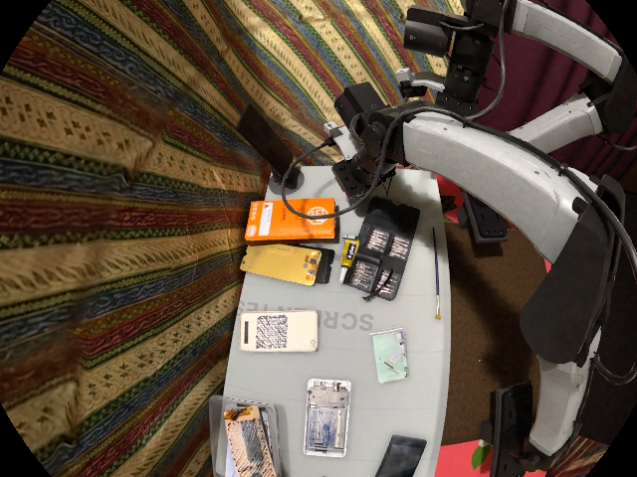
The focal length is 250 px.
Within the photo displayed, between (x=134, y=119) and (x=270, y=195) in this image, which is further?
(x=270, y=195)

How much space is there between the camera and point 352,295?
40.6cm

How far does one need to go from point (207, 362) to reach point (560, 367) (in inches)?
17.33

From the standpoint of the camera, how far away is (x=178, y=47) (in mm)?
219

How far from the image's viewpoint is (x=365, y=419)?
30.7 centimetres

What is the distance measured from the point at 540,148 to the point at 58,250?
1.996 ft

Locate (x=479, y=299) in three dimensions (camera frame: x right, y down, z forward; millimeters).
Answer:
(360, 137, 460)

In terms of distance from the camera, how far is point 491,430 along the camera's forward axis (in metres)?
0.288

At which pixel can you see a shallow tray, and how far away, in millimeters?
(389, 344), 359 millimeters

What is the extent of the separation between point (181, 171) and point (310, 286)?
10.89 inches

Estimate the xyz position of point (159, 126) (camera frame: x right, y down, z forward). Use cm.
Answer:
(-18.7, -13.2, 22.8)

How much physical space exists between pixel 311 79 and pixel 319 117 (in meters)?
0.130

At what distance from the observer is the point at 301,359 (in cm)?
36.6

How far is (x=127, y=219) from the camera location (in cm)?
19.5

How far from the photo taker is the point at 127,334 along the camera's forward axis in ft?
0.588

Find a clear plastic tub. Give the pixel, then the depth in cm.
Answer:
(217, 446), 27.8 cm

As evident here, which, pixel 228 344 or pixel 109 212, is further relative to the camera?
pixel 228 344

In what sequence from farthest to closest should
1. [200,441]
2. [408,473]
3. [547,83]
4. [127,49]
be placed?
1. [547,83]
2. [200,441]
3. [408,473]
4. [127,49]

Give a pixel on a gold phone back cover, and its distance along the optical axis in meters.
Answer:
[266, 327], 0.393 meters

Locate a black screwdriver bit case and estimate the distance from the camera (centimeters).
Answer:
[383, 237], 44.3 centimeters

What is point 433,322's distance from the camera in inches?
14.42
